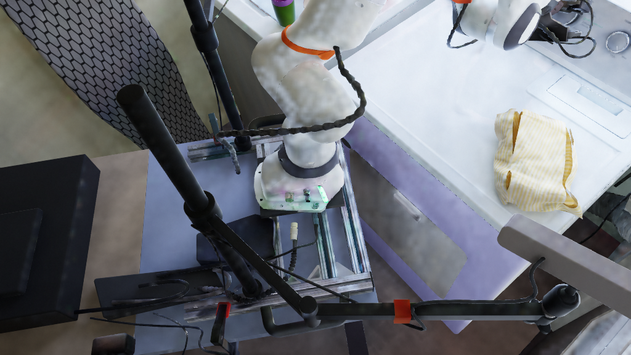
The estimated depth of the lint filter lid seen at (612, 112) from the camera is 1.13 m.
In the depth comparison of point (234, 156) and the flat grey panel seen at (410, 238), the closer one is point (234, 156).
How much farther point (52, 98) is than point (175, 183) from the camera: 1.07 m.
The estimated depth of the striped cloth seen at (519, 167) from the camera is 0.99 m.
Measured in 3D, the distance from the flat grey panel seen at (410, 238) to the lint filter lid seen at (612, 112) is 0.69 m.
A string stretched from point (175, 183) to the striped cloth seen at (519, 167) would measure 0.78 m.
